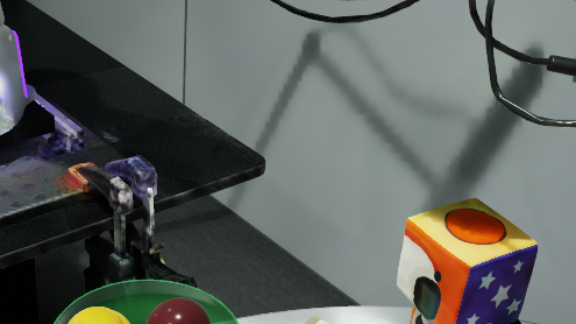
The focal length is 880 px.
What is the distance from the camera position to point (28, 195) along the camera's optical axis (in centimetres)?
88.8

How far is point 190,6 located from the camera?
221.3cm

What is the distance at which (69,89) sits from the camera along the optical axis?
113.5cm

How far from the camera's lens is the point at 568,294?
1.576 metres

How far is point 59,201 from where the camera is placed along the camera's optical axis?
35.00 inches

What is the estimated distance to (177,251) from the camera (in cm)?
216.6

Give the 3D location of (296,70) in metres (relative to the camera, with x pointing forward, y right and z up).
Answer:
(1.972, 0.018, 0.204)

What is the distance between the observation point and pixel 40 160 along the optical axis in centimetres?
94.9

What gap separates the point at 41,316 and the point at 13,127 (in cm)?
108.6

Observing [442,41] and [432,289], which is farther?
[442,41]

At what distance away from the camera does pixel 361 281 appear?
2.003 metres

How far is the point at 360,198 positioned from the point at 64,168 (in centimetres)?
106.8

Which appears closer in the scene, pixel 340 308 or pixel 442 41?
pixel 340 308

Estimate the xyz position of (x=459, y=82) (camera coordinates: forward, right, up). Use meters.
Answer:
(1.632, 0.315, 0.147)

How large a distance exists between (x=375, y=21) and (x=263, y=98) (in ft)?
1.412

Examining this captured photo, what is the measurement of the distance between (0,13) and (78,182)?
0.188 m

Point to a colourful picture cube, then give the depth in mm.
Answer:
(471, 288), 685 mm
